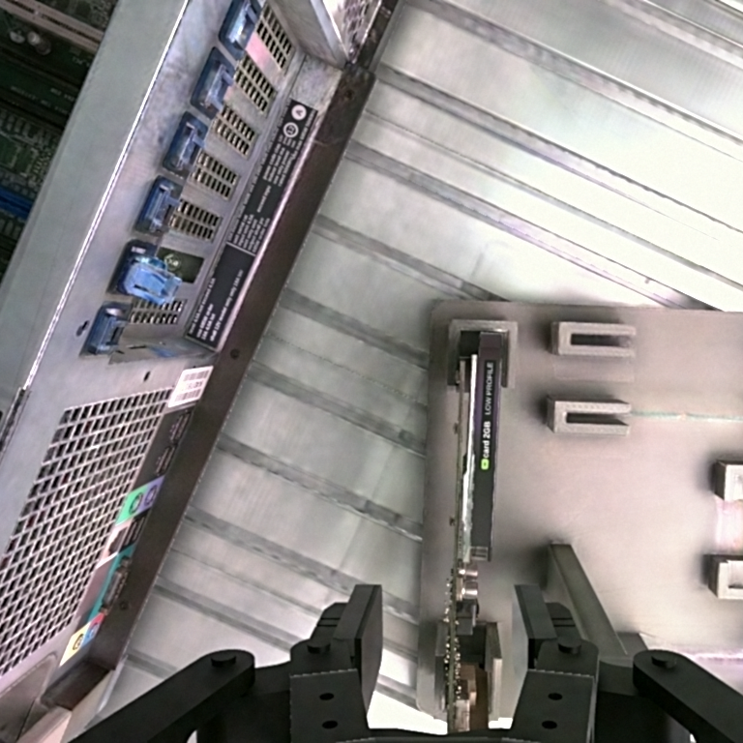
The Euclidean distance from the gripper fingertips to the gpu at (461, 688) is 123 mm.
Getting the TCP in line with the point at (600, 44) takes 72 mm to the right and 215 mm up.
The gap from the gripper tips to the point at (622, 636) is around 201 mm.
